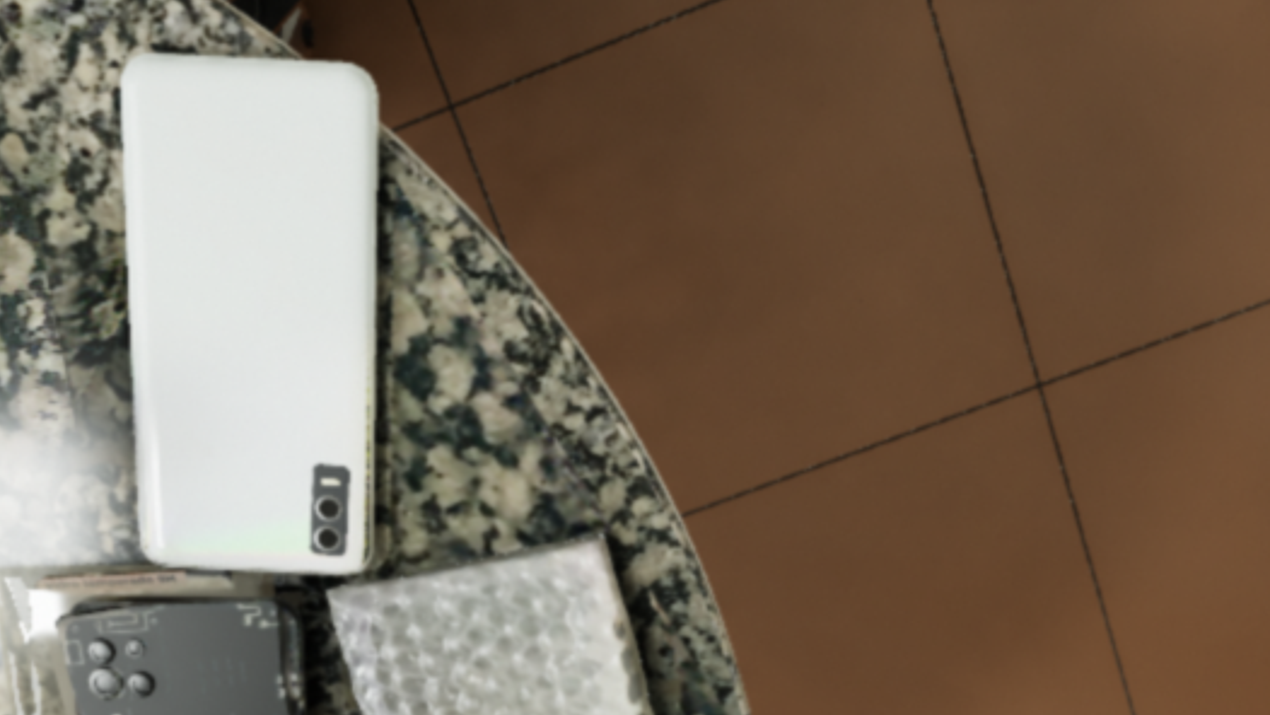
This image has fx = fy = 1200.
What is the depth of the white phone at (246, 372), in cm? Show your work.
Real span: about 15.6 cm
Endpoints: (244, 571), (250, 58)
Span in pixels = sqrt((250 - 244)^2 + (571 - 58)^2) = 513 px
Distance from the camera = focal length * real span / span in pixels = 1200 * 15.6 / 513 = 36.5 cm
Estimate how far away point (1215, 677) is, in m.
1.212
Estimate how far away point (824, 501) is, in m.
1.164
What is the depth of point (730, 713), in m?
0.407
